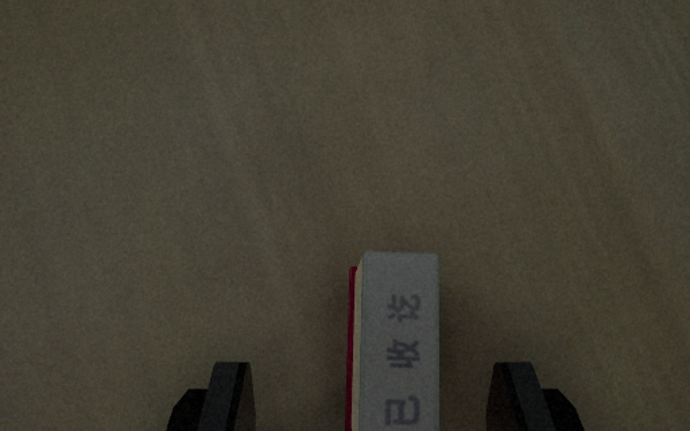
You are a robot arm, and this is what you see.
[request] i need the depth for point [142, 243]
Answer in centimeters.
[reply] 17.7 centimeters
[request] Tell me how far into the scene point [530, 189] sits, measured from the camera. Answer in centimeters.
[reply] 18.0 centimeters
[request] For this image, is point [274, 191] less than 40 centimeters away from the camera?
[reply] yes
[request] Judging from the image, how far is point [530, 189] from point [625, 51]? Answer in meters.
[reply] 0.051 meters
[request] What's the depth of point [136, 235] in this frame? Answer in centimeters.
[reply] 17.8 centimeters
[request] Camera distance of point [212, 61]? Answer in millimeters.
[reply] 188 millimeters
